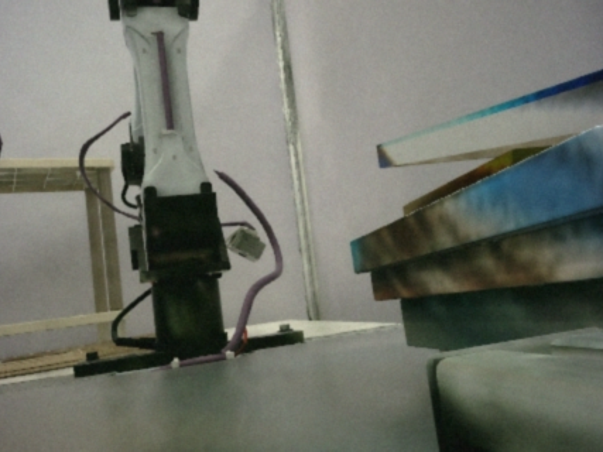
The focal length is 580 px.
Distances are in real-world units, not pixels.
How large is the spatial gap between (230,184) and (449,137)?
37.5 cm

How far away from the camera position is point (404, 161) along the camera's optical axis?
232 mm

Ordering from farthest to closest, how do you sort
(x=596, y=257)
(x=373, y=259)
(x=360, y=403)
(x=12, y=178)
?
(x=12, y=178)
(x=373, y=259)
(x=360, y=403)
(x=596, y=257)

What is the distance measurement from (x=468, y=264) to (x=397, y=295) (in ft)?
0.184

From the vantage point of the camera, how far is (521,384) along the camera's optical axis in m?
0.064

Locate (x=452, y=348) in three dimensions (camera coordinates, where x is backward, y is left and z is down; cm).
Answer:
(-18.3, -4.7, 3.8)

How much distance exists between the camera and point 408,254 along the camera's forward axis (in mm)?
183

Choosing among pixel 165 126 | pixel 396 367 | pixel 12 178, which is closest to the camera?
pixel 396 367

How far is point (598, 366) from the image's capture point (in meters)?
0.062

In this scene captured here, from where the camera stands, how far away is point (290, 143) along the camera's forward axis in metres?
1.380

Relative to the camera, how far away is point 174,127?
21.87 inches

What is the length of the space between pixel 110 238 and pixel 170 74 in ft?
1.883

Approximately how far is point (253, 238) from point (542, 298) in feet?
2.185

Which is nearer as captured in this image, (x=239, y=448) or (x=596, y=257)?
(x=596, y=257)

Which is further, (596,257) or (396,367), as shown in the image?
(396,367)

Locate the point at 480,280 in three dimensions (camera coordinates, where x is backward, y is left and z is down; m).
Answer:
(-0.152, -0.047, 0.014)

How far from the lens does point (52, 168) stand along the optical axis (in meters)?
1.080

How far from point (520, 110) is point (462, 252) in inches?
1.61

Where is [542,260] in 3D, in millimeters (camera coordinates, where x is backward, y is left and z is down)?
(-125, -52, 7)

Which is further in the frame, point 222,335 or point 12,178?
point 12,178

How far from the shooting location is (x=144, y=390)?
0.305 m

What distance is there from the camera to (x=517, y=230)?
12.6 cm

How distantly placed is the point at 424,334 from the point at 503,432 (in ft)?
0.449
